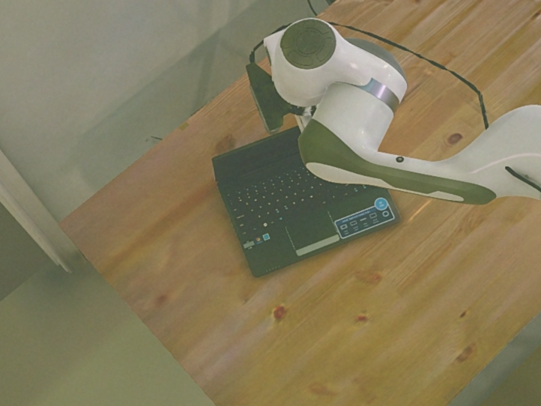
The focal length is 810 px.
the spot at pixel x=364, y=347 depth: 1.42 m
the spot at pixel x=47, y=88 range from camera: 1.72 m
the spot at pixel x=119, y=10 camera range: 1.71 m
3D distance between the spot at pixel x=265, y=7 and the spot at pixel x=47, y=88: 0.65 m
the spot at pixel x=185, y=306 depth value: 1.47 m
